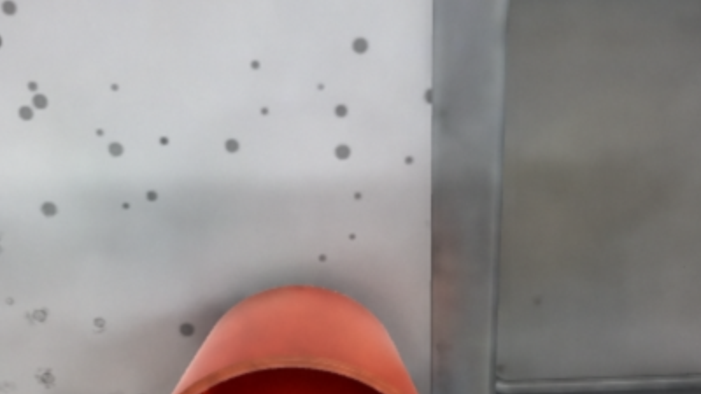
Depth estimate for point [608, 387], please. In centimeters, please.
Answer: Around 28.2 centimeters.
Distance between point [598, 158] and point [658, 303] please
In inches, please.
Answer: The distance is about 2.1 inches.
